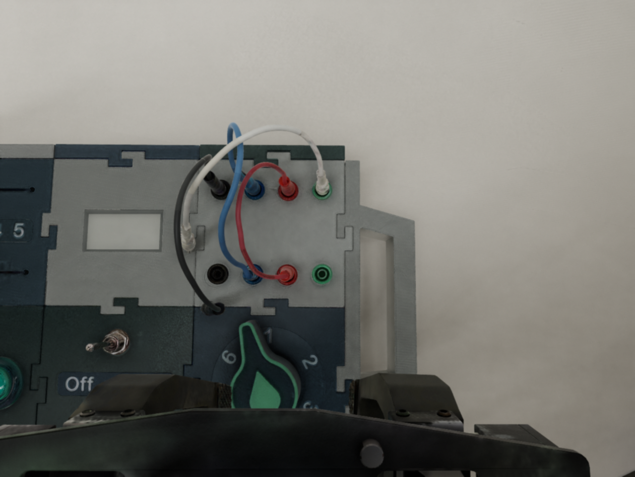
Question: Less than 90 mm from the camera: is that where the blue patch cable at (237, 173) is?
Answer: No.

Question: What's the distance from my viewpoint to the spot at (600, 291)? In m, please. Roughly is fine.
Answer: Around 0.35 m.

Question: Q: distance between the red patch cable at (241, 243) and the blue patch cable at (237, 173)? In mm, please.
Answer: Around 33 mm.

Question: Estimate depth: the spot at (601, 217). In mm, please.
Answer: Around 351 mm.

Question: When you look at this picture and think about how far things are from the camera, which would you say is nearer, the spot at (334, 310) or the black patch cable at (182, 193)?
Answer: The black patch cable at (182, 193).

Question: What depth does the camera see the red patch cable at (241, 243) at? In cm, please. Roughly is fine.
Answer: Around 19 cm.

